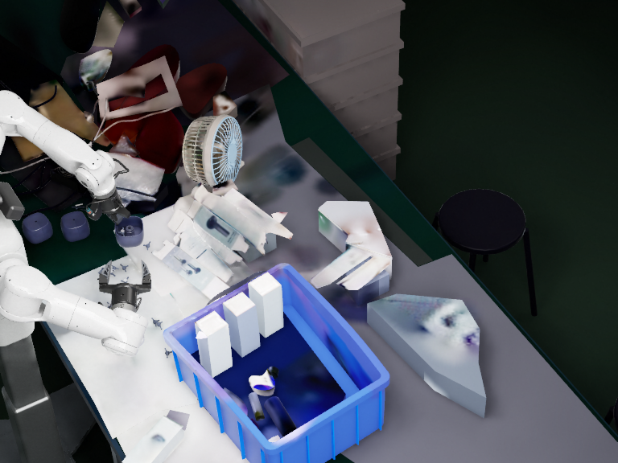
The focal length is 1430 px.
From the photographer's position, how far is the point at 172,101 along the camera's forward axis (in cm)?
485.6

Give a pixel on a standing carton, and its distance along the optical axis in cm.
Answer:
[248,333], 414.6 cm

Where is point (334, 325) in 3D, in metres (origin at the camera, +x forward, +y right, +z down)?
(4.122, 0.073, 0.272)

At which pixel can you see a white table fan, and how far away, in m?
(206, 160), 4.590 m

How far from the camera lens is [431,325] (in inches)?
165.65

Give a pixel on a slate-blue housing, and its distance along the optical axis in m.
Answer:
(131, 233), 4.304 m

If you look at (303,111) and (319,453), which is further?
(303,111)

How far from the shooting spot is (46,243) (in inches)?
181.60

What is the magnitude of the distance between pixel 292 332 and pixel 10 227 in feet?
3.02

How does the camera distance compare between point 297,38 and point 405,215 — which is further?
point 297,38

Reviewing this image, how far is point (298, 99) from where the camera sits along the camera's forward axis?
5080 millimetres

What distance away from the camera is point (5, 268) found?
12.365ft

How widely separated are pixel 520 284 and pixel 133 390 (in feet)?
6.01

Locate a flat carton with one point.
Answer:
(215, 283)

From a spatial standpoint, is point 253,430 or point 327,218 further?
point 327,218

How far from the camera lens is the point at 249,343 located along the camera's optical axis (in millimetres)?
4179

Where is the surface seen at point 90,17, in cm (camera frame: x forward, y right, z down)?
(538.4, -82.0, -80.5)

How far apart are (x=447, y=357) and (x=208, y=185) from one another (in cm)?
105.1

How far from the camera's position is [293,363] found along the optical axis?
164.42 inches

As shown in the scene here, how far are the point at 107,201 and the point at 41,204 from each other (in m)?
0.64

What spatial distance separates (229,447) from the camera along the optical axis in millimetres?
4037
